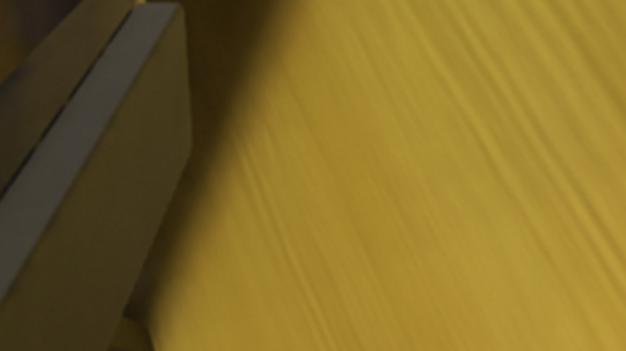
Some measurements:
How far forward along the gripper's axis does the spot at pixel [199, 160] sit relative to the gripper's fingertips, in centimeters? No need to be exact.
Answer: In the gripper's forward direction, the gap from the tips to the spot at pixel [199, 160] measures 33cm.
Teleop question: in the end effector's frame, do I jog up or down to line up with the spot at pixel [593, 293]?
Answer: For pointing at the spot at pixel [593, 293], the required vertical shift in the tool frame is down.
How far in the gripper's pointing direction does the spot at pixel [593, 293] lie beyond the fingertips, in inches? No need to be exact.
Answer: To be level with the spot at pixel [593, 293], the gripper must still advance 6in.
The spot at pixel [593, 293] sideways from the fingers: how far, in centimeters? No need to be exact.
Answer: In the left-right direction, the spot at pixel [593, 293] is displaced from the claw by 3cm to the right.
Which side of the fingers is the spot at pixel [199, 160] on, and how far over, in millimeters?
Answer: To line the gripper up with the spot at pixel [199, 160], it needs to move 84mm to the left.
